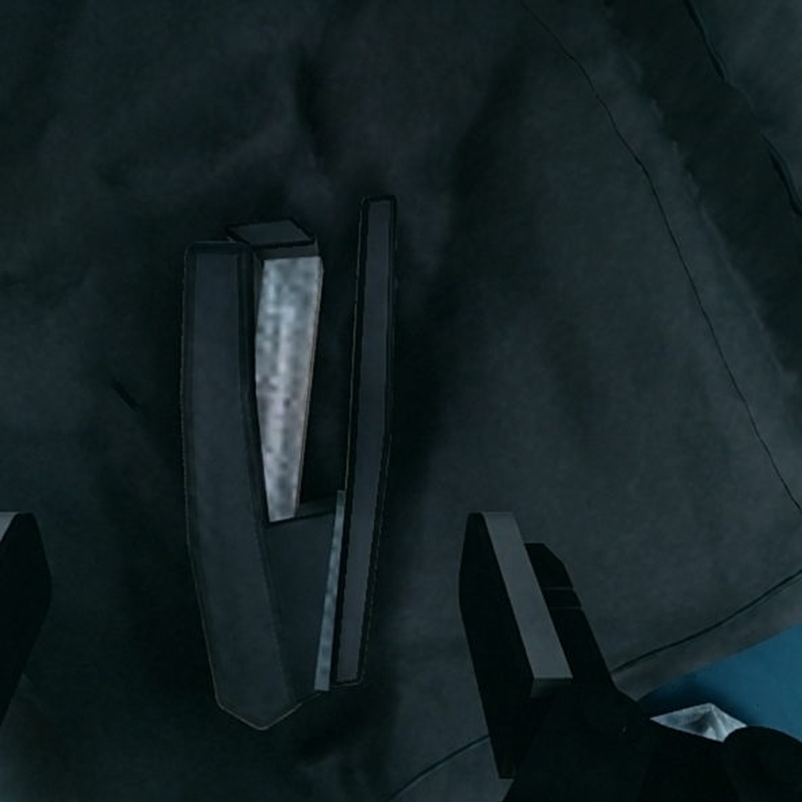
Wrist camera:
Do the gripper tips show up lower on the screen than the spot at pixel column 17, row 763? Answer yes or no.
No.

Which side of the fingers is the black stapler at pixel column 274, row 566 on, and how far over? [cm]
0.1cm right.

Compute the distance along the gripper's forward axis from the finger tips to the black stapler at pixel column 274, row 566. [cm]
3.3cm.

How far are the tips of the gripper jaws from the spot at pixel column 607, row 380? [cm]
10.7cm.

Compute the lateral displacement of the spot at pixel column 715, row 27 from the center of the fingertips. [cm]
10.0cm right.

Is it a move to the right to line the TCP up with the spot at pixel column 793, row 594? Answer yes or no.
Yes.

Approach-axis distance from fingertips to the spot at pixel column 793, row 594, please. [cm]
3.8cm.

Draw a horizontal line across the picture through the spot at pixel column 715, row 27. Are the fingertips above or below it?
Below.

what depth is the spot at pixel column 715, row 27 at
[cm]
16.5cm.

